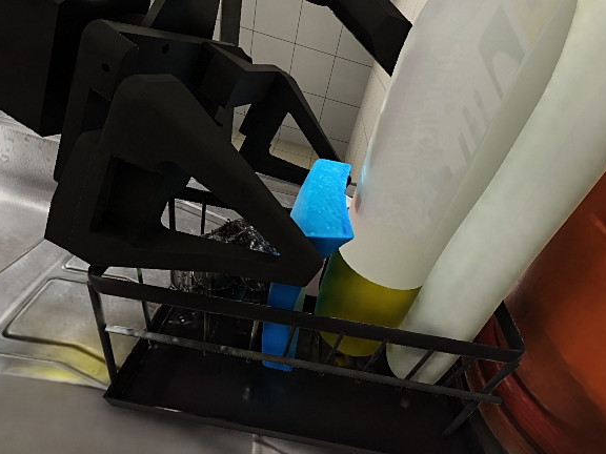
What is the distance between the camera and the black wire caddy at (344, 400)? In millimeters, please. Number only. 220
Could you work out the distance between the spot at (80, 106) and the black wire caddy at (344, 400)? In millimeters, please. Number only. 222
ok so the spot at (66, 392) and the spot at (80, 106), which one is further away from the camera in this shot spot at (66, 392)
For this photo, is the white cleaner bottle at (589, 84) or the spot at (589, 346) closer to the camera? white cleaner bottle at (589, 84)
